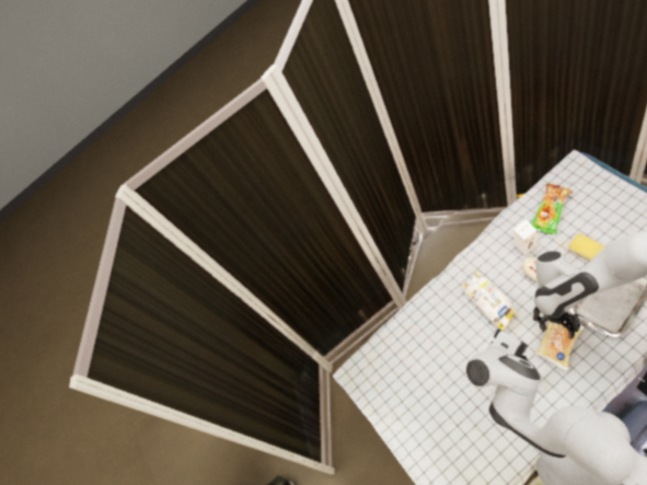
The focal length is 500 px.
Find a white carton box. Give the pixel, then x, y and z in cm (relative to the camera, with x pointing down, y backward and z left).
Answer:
[526,240], at (-0.8, -187.4, -75.9)

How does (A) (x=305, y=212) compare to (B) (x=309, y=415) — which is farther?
(B) (x=309, y=415)

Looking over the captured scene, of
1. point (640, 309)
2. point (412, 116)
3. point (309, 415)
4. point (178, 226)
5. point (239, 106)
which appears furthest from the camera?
point (309, 415)

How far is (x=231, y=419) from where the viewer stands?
1719 mm

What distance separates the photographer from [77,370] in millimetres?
1134

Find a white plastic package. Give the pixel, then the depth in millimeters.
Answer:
(503,310), 1851 millimeters

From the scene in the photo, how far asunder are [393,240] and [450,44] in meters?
0.993

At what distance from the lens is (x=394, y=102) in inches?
84.63

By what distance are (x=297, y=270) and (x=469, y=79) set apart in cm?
104.9

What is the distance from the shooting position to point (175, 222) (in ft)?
5.196

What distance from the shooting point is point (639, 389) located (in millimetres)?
1890

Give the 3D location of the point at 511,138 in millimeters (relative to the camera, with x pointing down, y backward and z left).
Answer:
(-481, -2313, -871)

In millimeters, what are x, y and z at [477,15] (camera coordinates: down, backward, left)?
(-806, -1780, -549)

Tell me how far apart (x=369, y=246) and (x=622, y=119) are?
125.6 centimetres

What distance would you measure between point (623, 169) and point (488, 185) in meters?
0.654

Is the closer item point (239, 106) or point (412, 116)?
point (239, 106)

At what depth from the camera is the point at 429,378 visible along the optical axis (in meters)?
1.866

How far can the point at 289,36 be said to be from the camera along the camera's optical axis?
4.837 feet

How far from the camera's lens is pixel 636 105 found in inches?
84.35
